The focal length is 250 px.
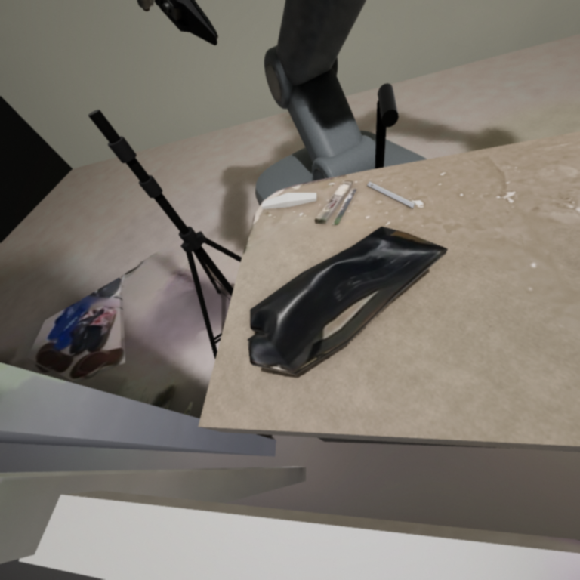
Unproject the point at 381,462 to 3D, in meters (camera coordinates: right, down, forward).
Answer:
(0.233, 0.441, 0.640)

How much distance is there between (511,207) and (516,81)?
196.0 centimetres

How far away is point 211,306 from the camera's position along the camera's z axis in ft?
3.50

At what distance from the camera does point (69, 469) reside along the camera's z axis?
0.82 meters

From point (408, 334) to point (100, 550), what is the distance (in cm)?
25.0

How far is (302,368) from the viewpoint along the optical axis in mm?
214

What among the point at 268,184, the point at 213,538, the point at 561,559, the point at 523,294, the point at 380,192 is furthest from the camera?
the point at 268,184

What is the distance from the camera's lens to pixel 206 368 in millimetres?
909

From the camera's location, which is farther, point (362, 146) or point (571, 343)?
point (362, 146)

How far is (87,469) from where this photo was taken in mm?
809

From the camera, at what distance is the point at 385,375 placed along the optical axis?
227 millimetres

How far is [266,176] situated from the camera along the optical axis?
104.1 cm

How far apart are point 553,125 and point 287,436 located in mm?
1801

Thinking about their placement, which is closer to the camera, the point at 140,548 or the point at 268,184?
the point at 140,548

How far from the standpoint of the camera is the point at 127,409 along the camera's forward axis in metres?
0.27

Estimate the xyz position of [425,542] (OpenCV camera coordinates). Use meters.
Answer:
(0.047, 0.088, 0.088)

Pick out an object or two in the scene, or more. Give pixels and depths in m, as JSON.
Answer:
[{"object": "narrow rectangular blade case", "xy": [337, 200], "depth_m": 0.369}, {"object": "black tripod stand", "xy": [111, 135], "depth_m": 0.423}, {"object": "black cylindrical bar", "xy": [390, 108], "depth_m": 0.394}, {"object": "white offcut", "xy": [280, 201], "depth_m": 0.400}, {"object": "glossy black sculpted panel", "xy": [309, 329], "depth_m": 0.245}]

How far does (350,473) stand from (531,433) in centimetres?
58.8
